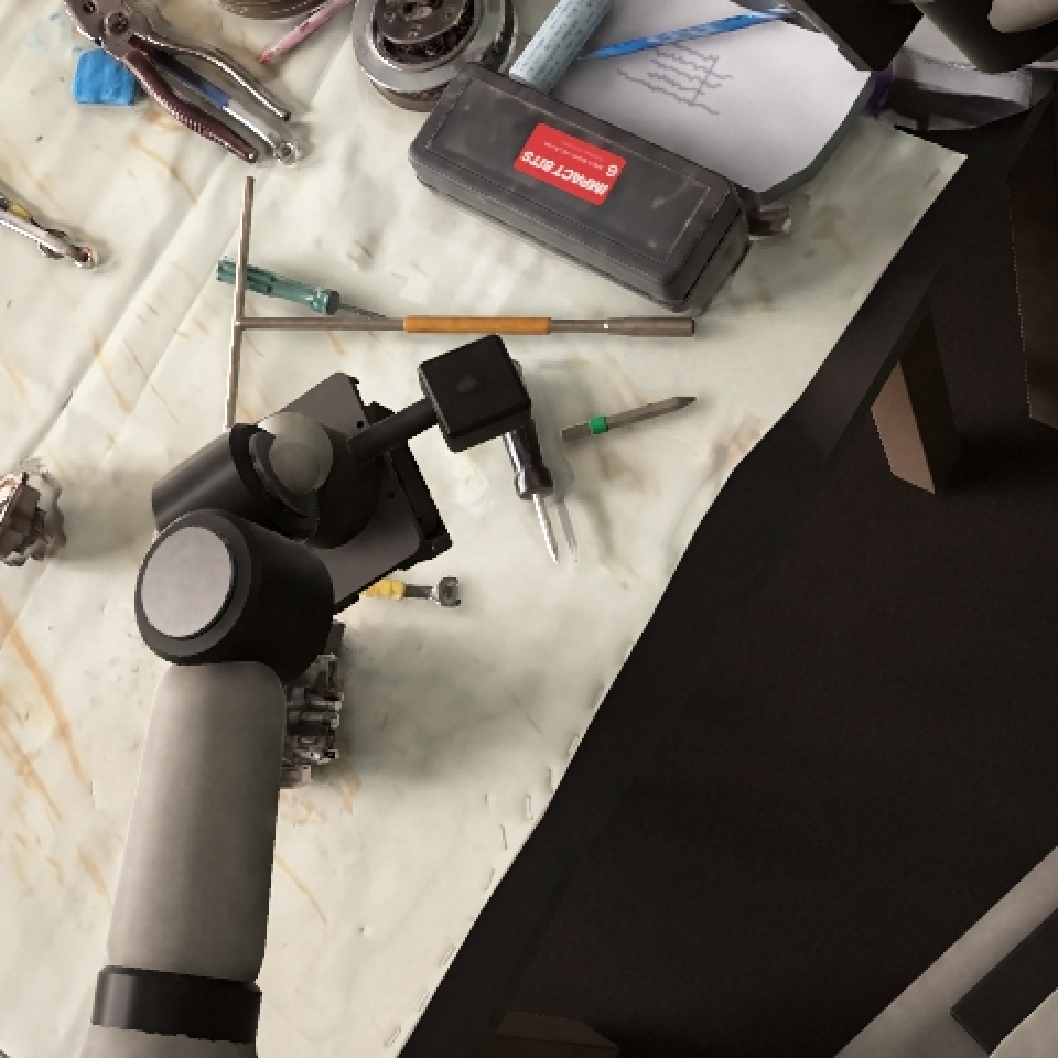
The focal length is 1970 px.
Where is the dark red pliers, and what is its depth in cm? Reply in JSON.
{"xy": [109, 31], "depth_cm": 138.1}
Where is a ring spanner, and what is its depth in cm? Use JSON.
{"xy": [243, 115], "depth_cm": 134.0}
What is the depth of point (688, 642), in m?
1.152
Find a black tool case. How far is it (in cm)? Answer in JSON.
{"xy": [602, 188], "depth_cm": 119.4}
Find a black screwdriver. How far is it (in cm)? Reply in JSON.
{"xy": [534, 483], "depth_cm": 118.3}
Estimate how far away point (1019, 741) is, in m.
1.856
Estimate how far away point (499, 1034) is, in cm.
151.7
